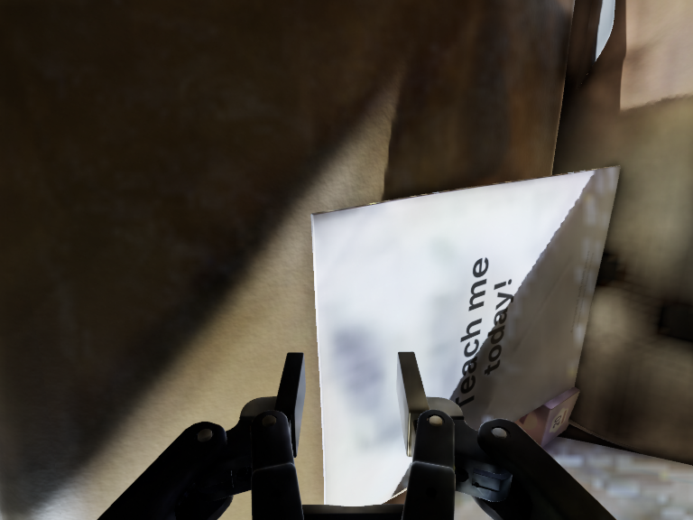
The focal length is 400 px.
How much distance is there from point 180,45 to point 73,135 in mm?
62

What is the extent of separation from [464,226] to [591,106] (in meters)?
0.206

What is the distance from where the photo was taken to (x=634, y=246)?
1.174 feet

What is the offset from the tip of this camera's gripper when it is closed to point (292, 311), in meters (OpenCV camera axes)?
(-0.033, -0.019, 0.058)

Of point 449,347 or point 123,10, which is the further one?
point 449,347

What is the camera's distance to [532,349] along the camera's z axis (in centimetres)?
36.7

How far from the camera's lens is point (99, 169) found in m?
0.180

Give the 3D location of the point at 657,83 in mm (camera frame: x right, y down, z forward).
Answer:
(253, -144, 325)

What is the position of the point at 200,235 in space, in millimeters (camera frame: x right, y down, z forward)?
(-74, -13, 203)

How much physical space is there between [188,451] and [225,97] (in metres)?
0.157

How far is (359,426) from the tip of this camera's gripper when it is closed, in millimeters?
111

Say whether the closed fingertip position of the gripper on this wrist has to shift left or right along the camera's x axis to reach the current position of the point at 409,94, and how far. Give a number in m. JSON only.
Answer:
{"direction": "right", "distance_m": 0.036}

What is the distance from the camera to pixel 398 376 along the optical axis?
168 millimetres

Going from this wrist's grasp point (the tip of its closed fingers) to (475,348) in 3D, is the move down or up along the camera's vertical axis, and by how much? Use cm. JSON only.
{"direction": "down", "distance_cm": 2.3}

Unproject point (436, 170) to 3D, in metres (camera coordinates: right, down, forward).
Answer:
(0.059, -0.059, 0.261)

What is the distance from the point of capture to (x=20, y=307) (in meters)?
0.185

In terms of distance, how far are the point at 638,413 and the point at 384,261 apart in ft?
1.083

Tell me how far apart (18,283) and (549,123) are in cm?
38.5

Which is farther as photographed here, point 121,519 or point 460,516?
point 460,516

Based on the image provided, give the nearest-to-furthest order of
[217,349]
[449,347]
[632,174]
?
[217,349]
[449,347]
[632,174]

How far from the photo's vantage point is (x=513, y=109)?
0.299 metres

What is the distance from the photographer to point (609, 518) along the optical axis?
95 millimetres

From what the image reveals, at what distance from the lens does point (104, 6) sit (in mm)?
169

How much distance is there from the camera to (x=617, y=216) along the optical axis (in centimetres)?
36.4

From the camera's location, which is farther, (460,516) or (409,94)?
(460,516)

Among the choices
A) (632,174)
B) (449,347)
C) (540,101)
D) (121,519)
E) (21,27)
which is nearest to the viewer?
(121,519)

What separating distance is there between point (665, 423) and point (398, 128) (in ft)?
1.232
